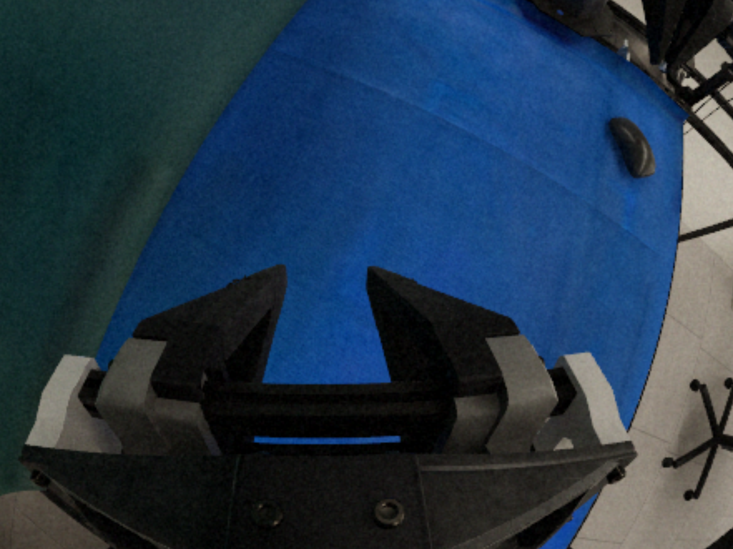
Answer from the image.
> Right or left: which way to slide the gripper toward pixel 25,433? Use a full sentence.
Compared with the jaws, pixel 25,433 is off to the left.
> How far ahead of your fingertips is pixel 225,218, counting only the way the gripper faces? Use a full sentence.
The approach-axis offset between the TCP and pixel 225,218 is 25.3 centimeters.
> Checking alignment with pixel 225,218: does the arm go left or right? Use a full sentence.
In the photo, pixel 225,218 is found to the left of the gripper.
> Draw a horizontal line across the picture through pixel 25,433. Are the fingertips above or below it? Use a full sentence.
In the picture, the fingertips are above pixel 25,433.
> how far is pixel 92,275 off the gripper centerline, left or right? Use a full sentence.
Measured left/right from the fingertips, pixel 92,275 sits 26.1 centimeters to the left.
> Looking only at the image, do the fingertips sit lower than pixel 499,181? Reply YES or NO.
YES.
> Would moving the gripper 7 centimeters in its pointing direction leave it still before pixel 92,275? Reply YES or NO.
YES.
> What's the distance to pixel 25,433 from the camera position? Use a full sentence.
The estimated depth of pixel 25,433 from the camera is 30.6 centimeters.
